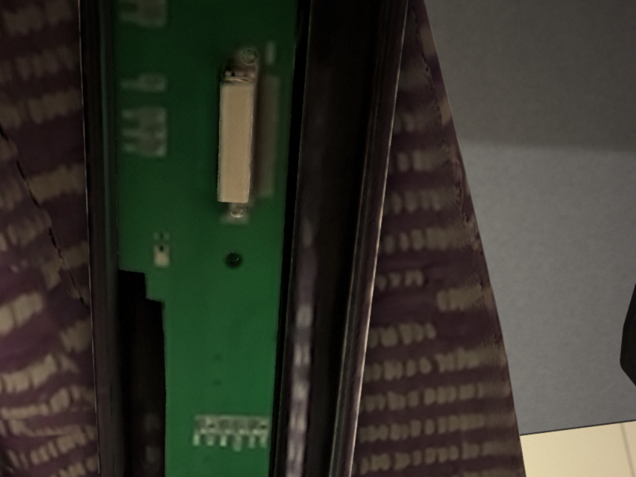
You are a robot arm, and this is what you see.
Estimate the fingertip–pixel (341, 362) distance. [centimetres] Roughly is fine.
about 3 centimetres
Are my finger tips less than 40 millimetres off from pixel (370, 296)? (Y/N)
Y
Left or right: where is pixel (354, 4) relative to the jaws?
right
